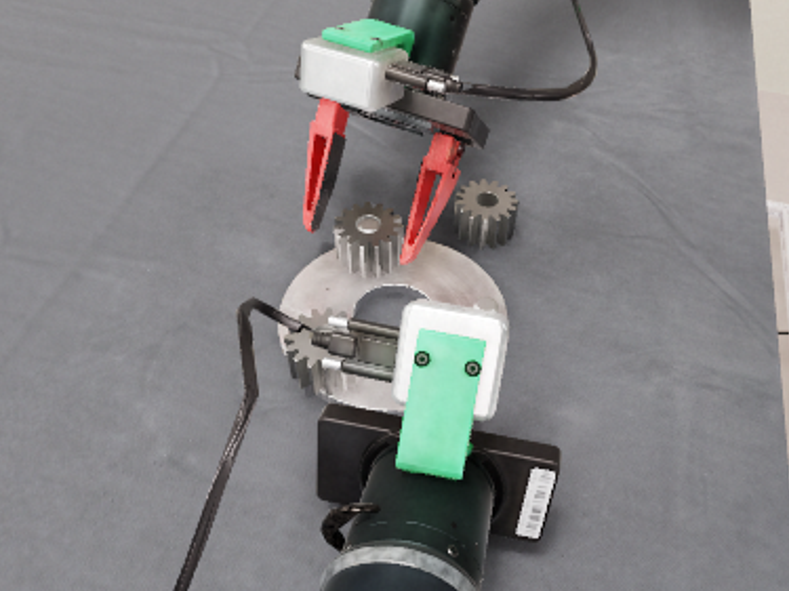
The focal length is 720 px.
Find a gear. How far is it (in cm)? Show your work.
Position in the image: (375, 257)
Edges: (369, 201), (369, 271)
Span in the image = 271 - 201 = 70 px
Actual span: about 4.4 cm
Depth = focal length * actual span / span in the image = 720 * 4.4 / 70 = 45.3 cm
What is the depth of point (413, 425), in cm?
27.9
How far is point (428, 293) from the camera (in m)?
0.443
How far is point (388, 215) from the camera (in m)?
0.445
